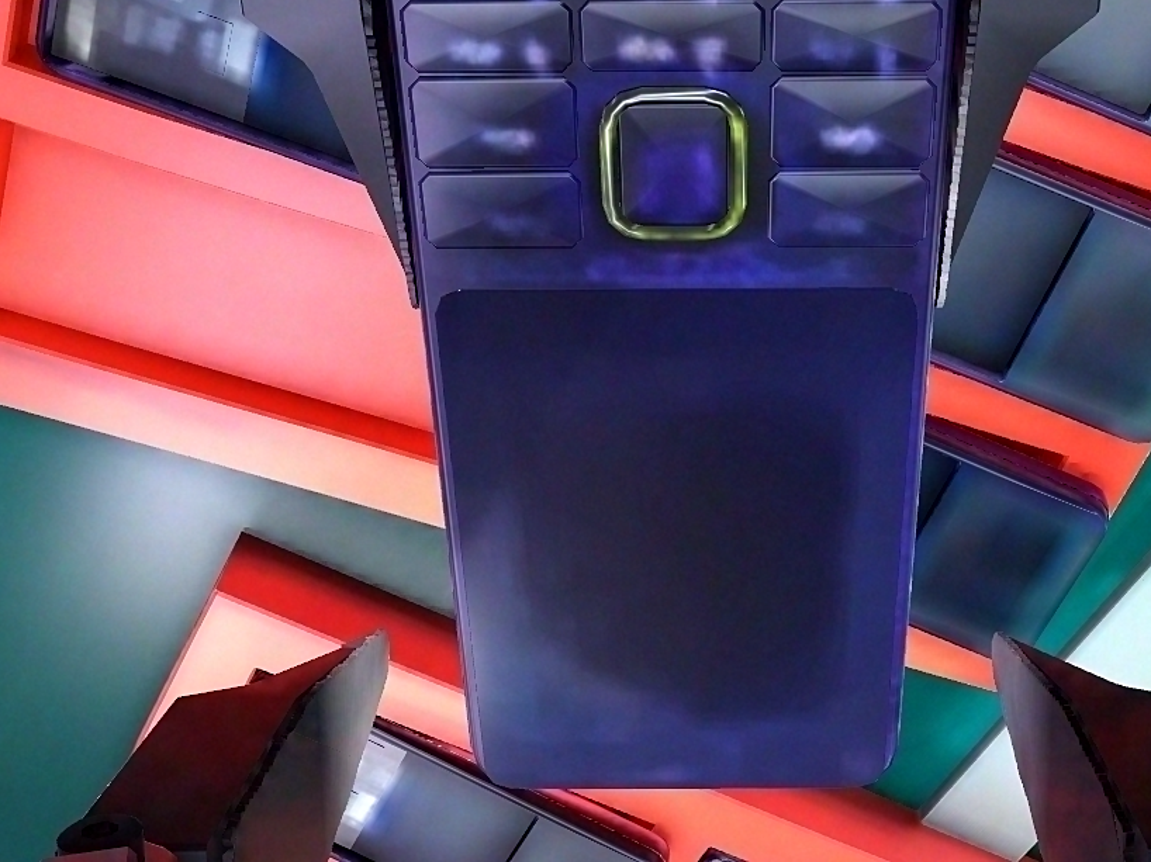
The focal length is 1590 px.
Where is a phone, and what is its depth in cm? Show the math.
Location: (690, 118)
Endpoints: (416, 285), (935, 285)
Size in the image = 935 - 416 = 519 px
Real size: about 5.3 cm
Depth = focal length * real size / size in the image = 1590 * 5.3 / 519 = 16.2 cm
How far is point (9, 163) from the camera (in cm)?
36.5
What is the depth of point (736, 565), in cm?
18.3
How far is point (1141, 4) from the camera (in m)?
0.328
